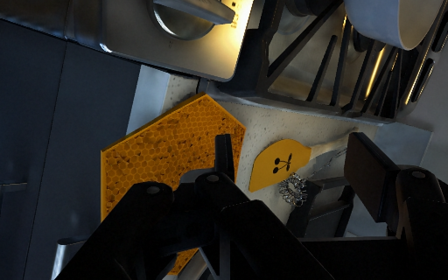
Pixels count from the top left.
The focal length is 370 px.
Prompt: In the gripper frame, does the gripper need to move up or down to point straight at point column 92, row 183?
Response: down

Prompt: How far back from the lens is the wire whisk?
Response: about 501 mm

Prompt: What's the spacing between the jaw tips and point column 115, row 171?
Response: about 170 mm

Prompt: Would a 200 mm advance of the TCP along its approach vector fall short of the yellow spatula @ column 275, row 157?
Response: yes

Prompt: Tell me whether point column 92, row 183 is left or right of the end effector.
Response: left

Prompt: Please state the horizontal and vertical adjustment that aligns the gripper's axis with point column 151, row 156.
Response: left 84 mm, down 62 mm

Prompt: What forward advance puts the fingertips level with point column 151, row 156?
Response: about 126 mm

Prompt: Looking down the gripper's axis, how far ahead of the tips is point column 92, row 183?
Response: about 202 mm

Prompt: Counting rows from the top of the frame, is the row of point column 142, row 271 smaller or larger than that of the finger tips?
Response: larger

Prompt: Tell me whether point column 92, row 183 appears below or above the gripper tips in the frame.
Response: below

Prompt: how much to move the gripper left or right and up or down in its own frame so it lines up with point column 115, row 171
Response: left 110 mm, down 68 mm

